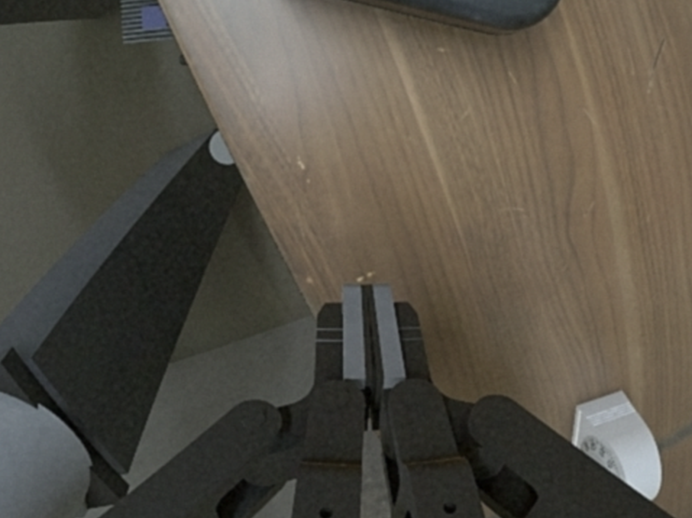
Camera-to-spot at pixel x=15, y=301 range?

131.1 centimetres

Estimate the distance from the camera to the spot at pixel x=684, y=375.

40.2 centimetres

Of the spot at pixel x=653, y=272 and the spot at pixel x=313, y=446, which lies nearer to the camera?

the spot at pixel x=313, y=446

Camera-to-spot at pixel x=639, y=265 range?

34.6 centimetres

